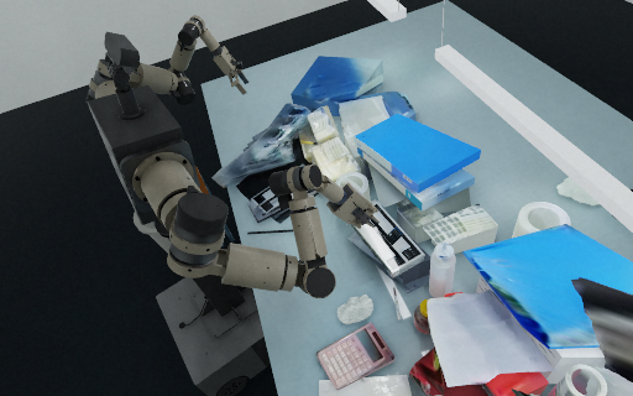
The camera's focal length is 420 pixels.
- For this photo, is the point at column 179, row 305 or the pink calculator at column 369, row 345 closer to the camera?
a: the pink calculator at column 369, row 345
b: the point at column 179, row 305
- a
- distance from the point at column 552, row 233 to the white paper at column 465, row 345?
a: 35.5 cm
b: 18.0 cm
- a
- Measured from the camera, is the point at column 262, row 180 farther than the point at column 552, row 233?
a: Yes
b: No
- a
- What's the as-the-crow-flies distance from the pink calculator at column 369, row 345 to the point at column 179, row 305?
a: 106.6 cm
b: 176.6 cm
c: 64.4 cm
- a
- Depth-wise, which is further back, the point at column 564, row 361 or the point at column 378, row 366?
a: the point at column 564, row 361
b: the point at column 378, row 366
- b
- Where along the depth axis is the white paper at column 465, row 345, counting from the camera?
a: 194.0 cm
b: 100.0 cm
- b
